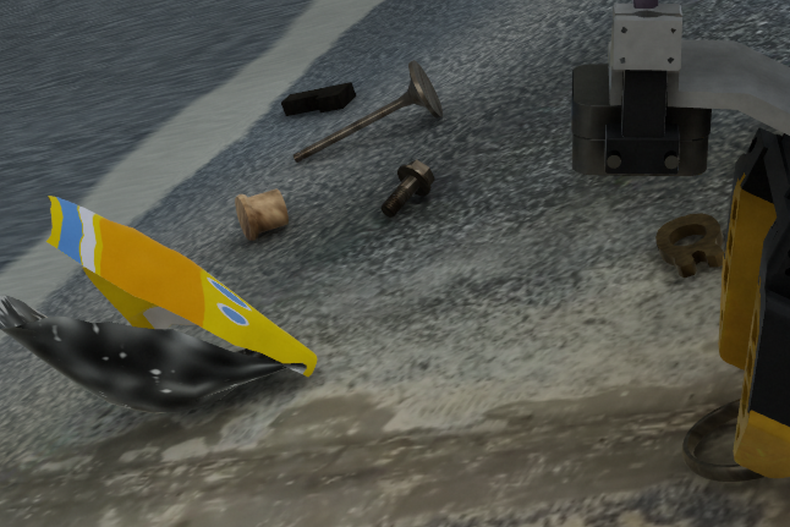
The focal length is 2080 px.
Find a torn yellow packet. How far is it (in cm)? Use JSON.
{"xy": [113, 353], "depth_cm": 83.3}
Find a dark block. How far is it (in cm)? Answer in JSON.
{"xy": [319, 100], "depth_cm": 121.5}
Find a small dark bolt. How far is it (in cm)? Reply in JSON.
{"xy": [421, 177], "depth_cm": 101.4}
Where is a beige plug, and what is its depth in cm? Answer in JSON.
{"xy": [252, 218], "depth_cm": 104.6}
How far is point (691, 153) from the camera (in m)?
0.633
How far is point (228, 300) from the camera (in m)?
0.859
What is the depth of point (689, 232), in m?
0.860
